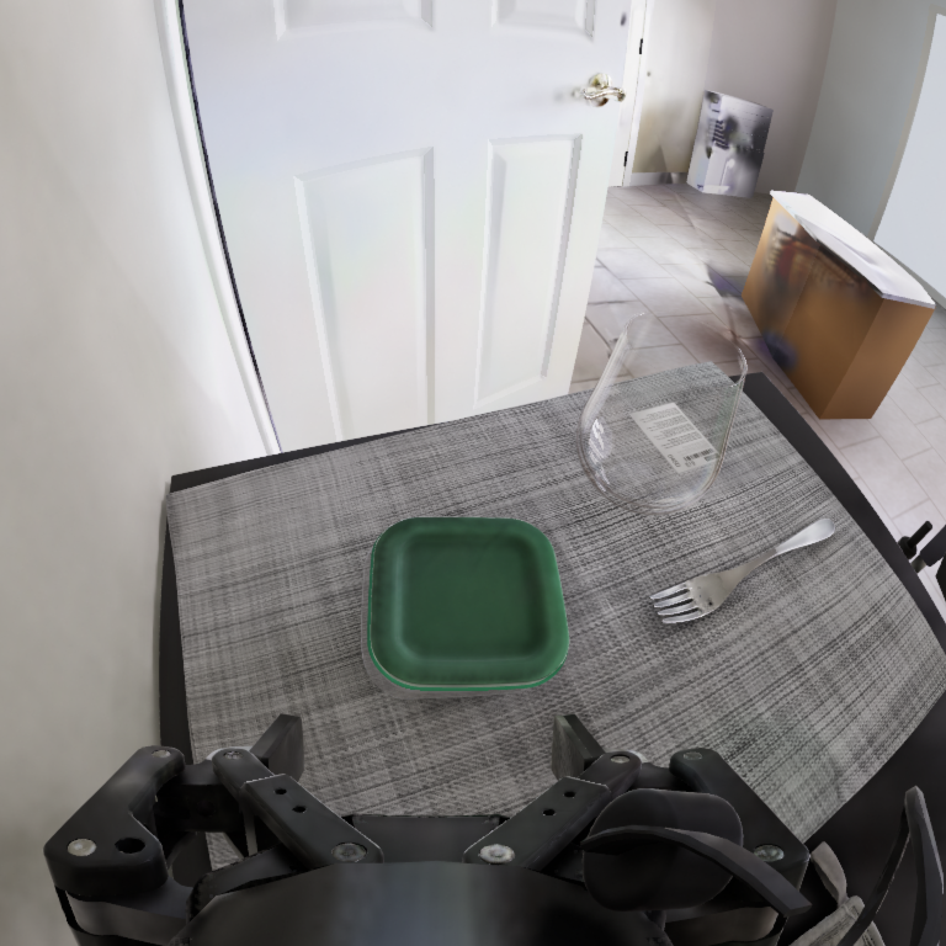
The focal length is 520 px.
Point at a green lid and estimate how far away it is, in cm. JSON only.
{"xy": [426, 599], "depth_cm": 22.7}
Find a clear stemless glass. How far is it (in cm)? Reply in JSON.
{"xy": [668, 396], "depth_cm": 22.4}
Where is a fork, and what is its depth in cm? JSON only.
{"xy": [711, 588], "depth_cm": 26.3}
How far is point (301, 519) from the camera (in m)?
0.304
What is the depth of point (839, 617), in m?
0.244
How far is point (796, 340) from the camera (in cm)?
151.3
